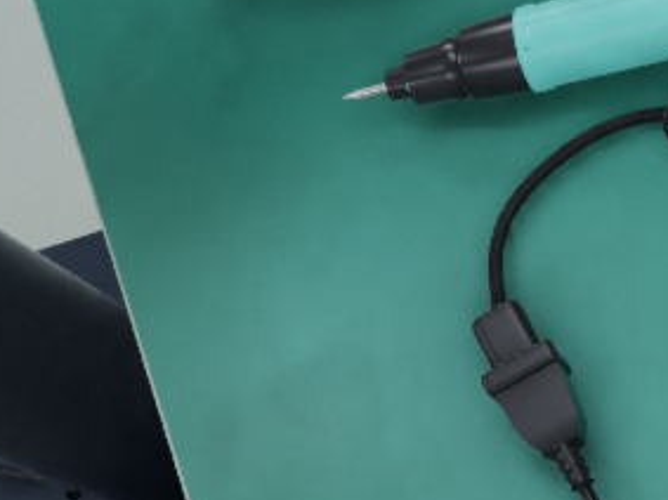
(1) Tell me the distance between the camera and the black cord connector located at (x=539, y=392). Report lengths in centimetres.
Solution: About 45.9 cm.
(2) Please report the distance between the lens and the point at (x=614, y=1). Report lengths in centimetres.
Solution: About 49.0 cm.
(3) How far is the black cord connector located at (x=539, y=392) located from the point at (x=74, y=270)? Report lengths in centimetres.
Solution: About 95.1 cm.
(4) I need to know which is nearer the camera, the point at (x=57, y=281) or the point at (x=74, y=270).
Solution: The point at (x=57, y=281).
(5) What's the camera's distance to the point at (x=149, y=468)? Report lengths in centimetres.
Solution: About 109.6 cm.
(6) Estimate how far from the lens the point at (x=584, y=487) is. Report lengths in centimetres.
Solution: About 44.5 cm.
